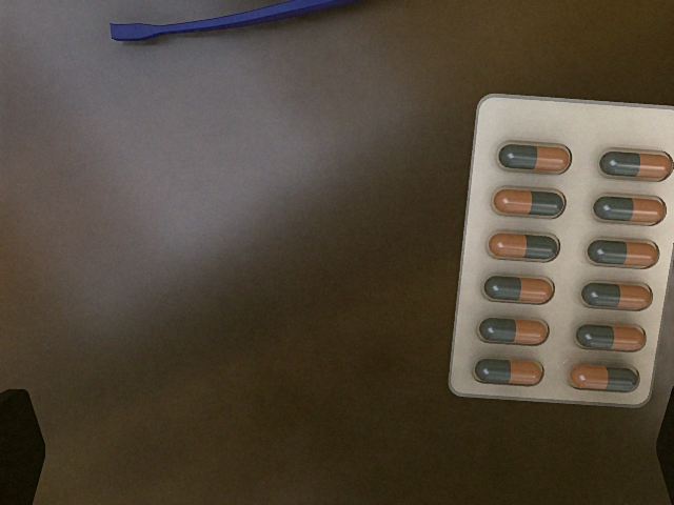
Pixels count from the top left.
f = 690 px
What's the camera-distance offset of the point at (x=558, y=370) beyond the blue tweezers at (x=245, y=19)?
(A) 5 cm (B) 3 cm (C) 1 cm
(B)
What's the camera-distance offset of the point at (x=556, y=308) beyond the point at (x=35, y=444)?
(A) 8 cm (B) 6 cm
(A)
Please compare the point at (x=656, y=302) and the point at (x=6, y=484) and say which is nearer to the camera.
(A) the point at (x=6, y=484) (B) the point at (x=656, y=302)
(A)
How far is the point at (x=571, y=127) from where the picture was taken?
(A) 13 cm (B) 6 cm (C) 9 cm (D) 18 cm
(D)
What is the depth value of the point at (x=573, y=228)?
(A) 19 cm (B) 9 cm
(A)
